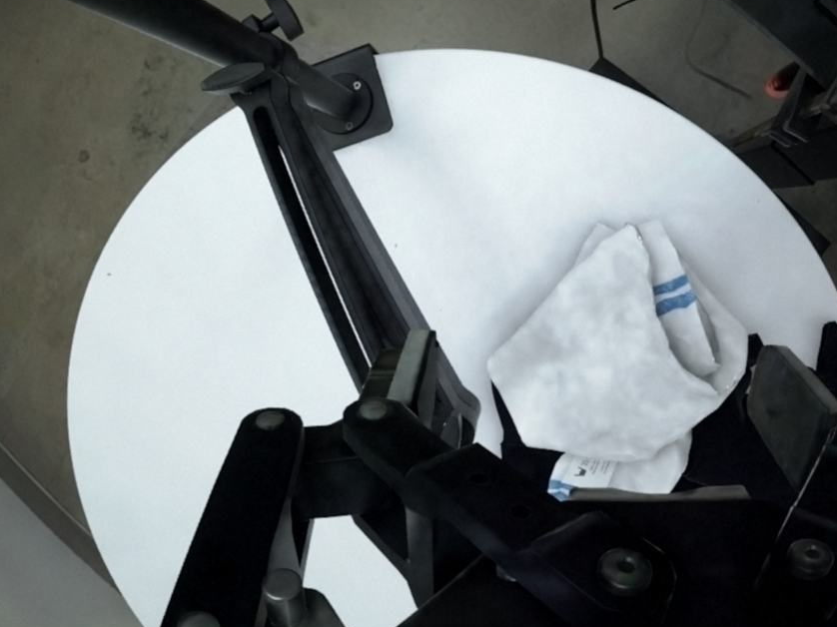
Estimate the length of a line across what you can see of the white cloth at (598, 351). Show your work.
Actual size ≈ 16.3 cm
Endpoints: (540, 305), (692, 426)
Apparent size = sqrt((692 - 540)^2 + (426 - 305)^2) = 194 px
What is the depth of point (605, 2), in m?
1.183
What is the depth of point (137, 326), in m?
0.592
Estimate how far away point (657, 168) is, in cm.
52.9
